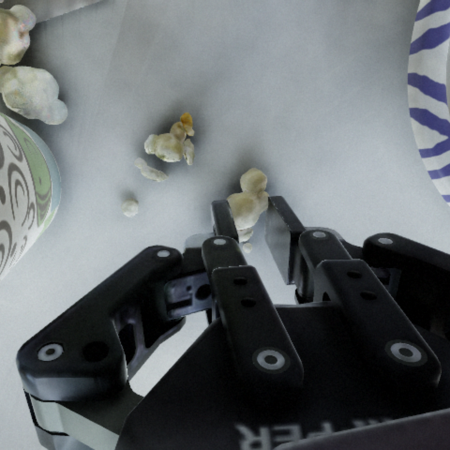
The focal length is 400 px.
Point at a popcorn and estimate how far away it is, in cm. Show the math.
Location: (249, 214)
Edge pixels: (230, 195), (261, 213)
Apparent size = sqrt((261 - 230)**2 + (213 - 195)**2) = 36 px
Actual size ~ 1.5 cm
Depth = focal length * actual size / apparent size = 400 * 1.5 / 36 = 16.7 cm
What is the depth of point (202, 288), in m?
0.125
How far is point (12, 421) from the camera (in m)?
0.197
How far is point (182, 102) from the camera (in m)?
0.170
